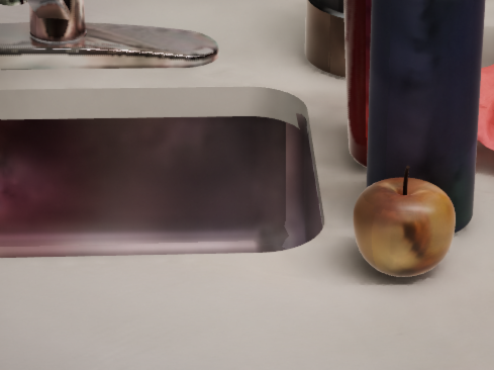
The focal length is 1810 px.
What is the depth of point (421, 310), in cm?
111.5
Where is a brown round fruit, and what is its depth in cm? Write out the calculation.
Pixel: (404, 210)
Opposite edges: (358, 249), (450, 201)
Apparent span = sqrt((450 - 358)^2 + (249 - 201)^2) = 104 px
Physical span: about 6.6 cm
Depth = focal length * physical span / apparent span = 1810 * 6.6 / 104 = 114.9 cm
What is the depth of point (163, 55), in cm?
143.6
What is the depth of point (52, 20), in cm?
142.7
